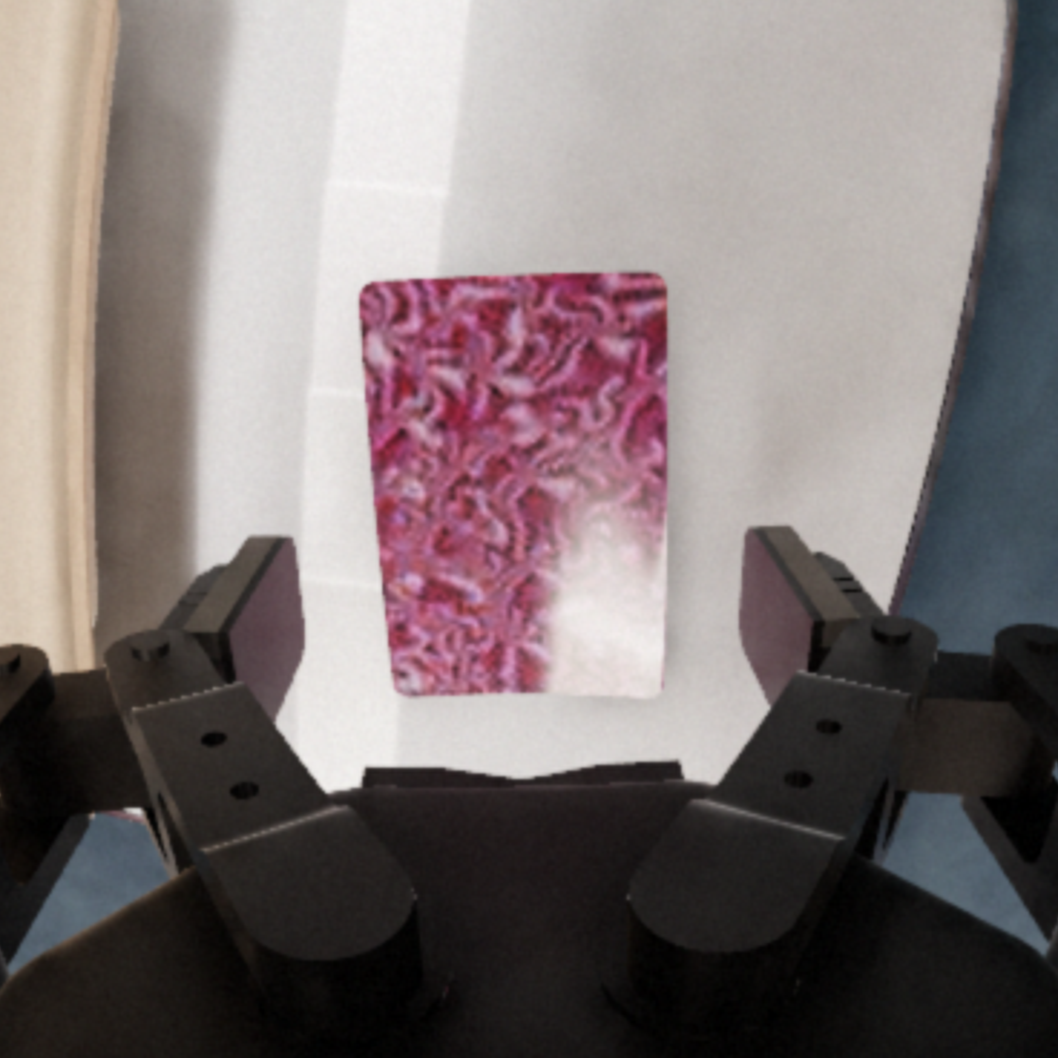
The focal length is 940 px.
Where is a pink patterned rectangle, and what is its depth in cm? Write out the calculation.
Position in the image: (567, 426)
Edge pixels: (371, 484), (666, 484)
Size in pixels = 666 - 371 = 295 px
Real size ~ 5.7 cm
Distance from the camera = focal length * real size / size in pixels = 940 * 5.7 / 295 = 18.2 cm
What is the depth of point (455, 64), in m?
0.163
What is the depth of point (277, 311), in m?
0.173
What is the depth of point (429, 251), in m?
0.171
